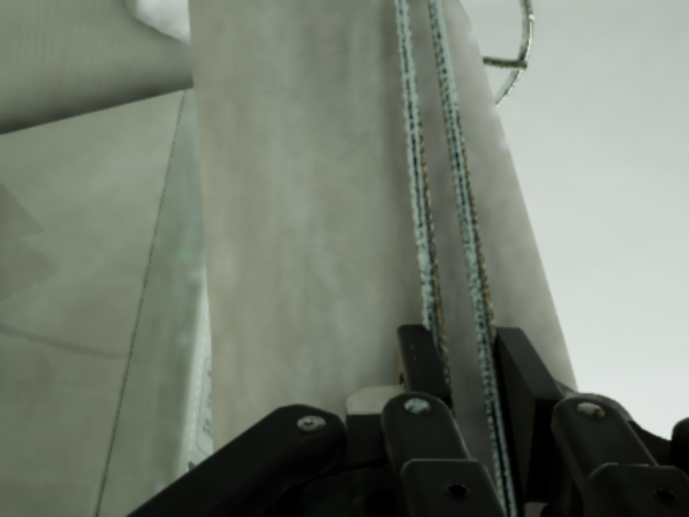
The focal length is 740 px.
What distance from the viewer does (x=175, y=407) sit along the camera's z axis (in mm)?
292

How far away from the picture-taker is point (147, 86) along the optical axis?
0.445 meters

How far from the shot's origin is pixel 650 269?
584 millimetres

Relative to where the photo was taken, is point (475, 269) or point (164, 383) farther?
point (164, 383)

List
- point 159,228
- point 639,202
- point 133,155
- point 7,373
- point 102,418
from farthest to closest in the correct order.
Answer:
point 639,202 > point 133,155 > point 159,228 > point 7,373 > point 102,418

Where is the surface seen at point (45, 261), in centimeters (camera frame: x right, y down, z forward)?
(-14.7, 0.2, 36.3)

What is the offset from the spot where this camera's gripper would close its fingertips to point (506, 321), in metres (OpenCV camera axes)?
(0.017, -0.009, 0.021)

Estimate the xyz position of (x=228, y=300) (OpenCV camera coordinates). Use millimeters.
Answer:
(-34, 12, 215)

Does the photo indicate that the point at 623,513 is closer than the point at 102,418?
Yes

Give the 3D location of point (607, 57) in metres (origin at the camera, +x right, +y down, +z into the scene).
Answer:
(0.154, -0.118, 0.433)

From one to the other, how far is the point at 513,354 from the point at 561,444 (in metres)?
0.032

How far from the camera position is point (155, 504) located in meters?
0.098

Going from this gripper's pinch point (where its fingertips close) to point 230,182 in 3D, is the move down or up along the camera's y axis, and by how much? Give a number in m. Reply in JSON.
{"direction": "up", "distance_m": 0.049}

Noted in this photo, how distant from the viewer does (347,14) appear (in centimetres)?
26.0

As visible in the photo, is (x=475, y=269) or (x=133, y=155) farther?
(x=133, y=155)

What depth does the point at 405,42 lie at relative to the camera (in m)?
0.227

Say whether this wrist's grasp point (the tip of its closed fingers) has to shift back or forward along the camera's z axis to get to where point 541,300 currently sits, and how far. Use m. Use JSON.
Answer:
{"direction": "forward", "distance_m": 0.038}

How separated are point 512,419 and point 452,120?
0.296ft

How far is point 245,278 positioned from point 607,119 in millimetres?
336

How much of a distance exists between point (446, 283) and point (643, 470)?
0.315 feet

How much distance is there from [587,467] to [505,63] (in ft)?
0.825

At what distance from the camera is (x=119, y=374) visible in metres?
0.304

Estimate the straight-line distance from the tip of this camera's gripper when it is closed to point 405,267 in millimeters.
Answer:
34

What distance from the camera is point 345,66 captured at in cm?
24.3

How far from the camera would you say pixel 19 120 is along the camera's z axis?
46.4 centimetres

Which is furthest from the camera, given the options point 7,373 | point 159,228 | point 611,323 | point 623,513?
point 611,323

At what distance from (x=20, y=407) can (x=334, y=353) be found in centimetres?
18.6
